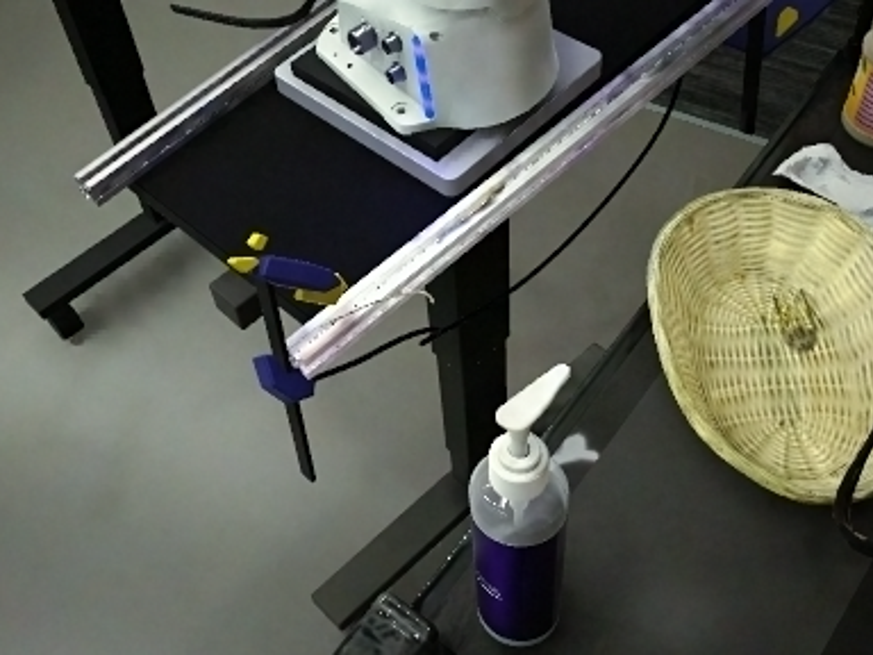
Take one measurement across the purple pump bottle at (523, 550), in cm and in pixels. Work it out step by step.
Physical size ≈ 4.5 cm
Edge pixels: (473, 550), (565, 550)
Size in the image = 565 − 473 = 92 px
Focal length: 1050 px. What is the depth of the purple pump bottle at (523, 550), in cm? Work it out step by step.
Depth = focal length × physical size ÷ size in the image = 1050 × 4.5 ÷ 92 = 51.4 cm
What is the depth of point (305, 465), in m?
0.908
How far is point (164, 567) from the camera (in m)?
1.565
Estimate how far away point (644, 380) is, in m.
0.689
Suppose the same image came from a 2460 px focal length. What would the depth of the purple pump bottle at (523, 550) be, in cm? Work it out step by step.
Depth = focal length × physical size ÷ size in the image = 2460 × 4.5 ÷ 92 = 120.3 cm
